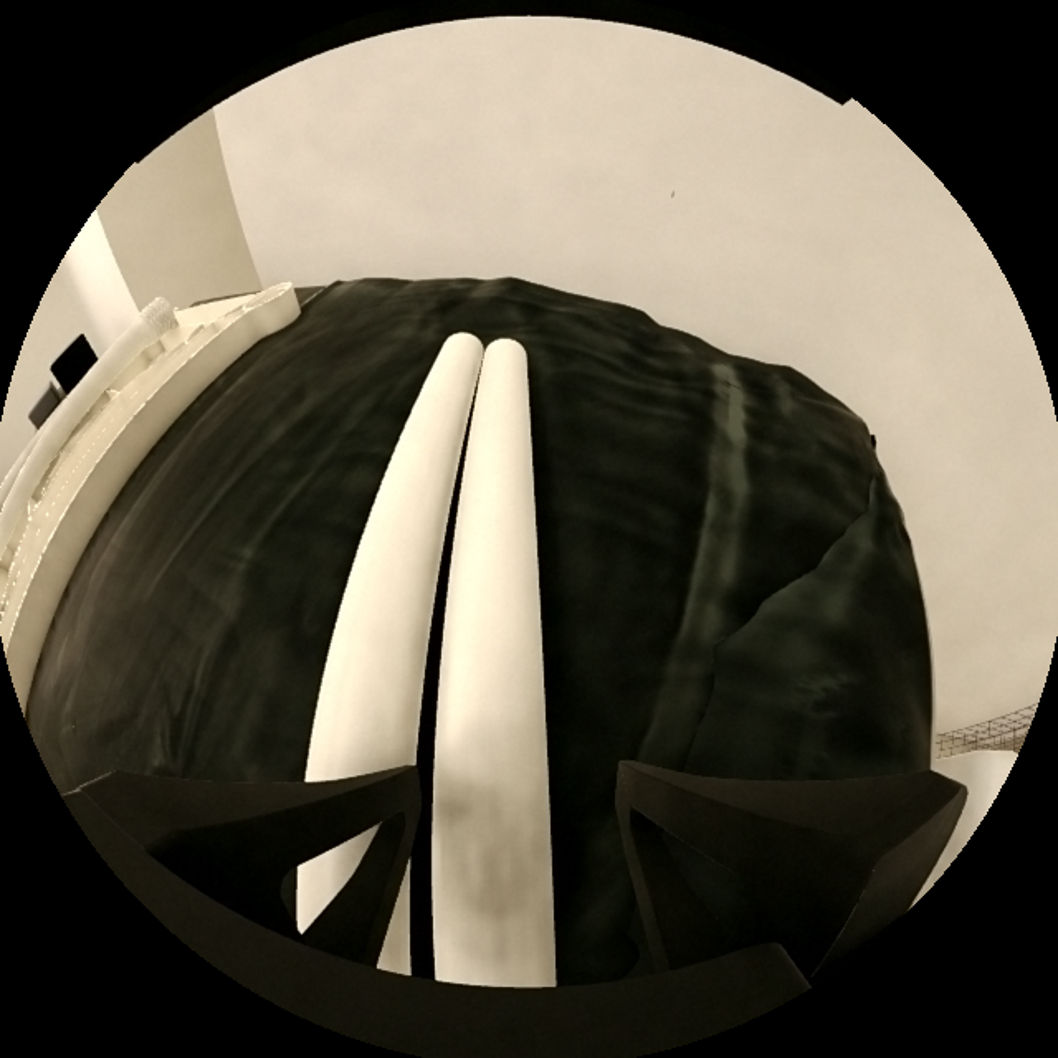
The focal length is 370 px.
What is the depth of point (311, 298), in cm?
32.2
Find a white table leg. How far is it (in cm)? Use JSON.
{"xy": [493, 543], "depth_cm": 12.4}
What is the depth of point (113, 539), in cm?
15.7
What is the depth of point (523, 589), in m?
0.12
